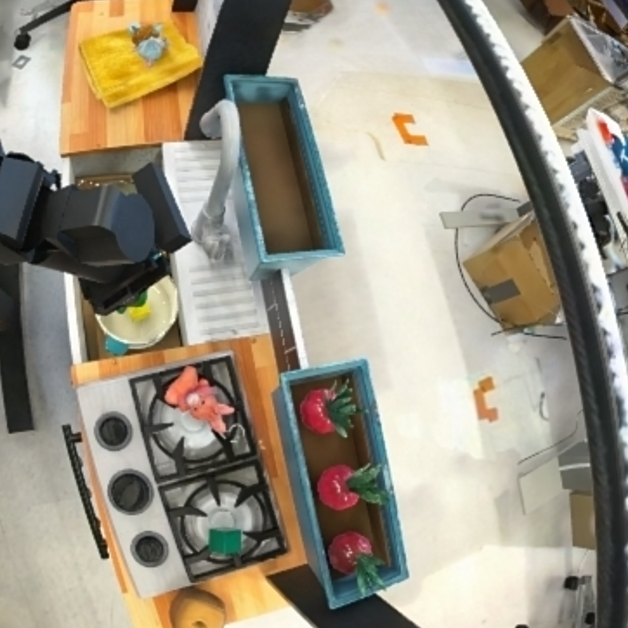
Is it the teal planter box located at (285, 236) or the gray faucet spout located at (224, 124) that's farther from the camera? teal planter box
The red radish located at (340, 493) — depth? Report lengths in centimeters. 42.4
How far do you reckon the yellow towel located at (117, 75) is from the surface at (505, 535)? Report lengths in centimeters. 175.5
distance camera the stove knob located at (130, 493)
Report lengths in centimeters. 46.6
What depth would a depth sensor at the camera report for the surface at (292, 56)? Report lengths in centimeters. 152.1
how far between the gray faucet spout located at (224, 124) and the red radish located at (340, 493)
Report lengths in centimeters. 40.4
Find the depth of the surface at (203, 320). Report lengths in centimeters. 58.8
